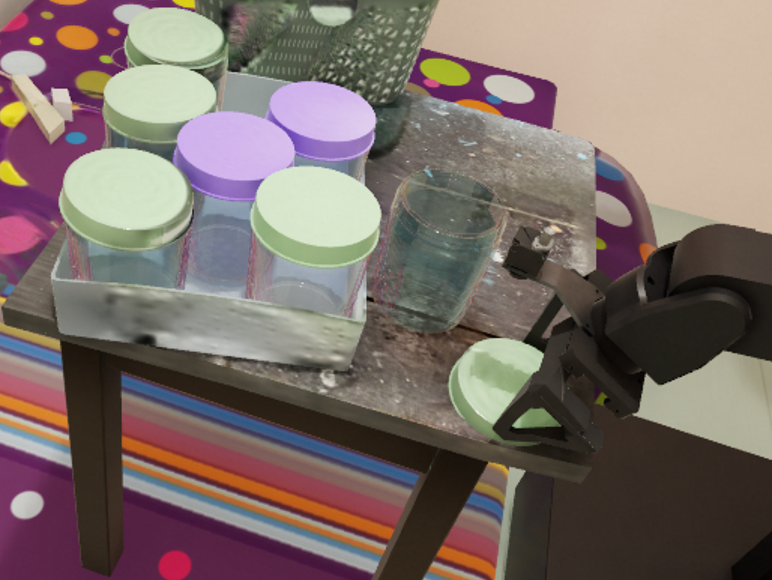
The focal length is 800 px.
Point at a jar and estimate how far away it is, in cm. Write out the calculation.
Pixel: (146, 269)
Endpoints: (69, 254), (189, 257)
Size in pixels = √((189 − 69)² + (257 − 254)²) = 120 px
Actual size ≈ 8.8 cm
Distance = focal length × actual size / size in pixels = 800 × 8.8 / 120 = 58.7 cm
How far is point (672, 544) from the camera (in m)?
1.148
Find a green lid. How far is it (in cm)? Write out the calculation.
Pixel: (317, 224)
Endpoints: (250, 209), (378, 225)
Size in pixels = √((378 − 250)² + (225 − 209)²) = 129 px
Actual size ≈ 9.3 cm
Distance = focal length × actual size / size in pixels = 800 × 9.3 / 129 = 57.7 cm
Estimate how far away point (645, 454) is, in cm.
125.9
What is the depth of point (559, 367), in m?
0.537
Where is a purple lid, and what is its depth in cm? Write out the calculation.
Pixel: (310, 107)
Endpoints: (266, 113), (373, 129)
Size in pixels = √((373 − 266)² + (129 − 113)²) = 108 px
Actual size ≈ 9.3 cm
Distance = focal length × actual size / size in pixels = 800 × 9.3 / 108 = 68.9 cm
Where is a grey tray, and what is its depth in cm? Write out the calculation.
Pixel: (212, 332)
Endpoints: (52, 287), (364, 322)
Size in pixels = √((364 − 52)² + (322 − 287)²) = 314 px
Actual size ≈ 23.2 cm
Distance = focal length × actual size / size in pixels = 800 × 23.2 / 314 = 59.1 cm
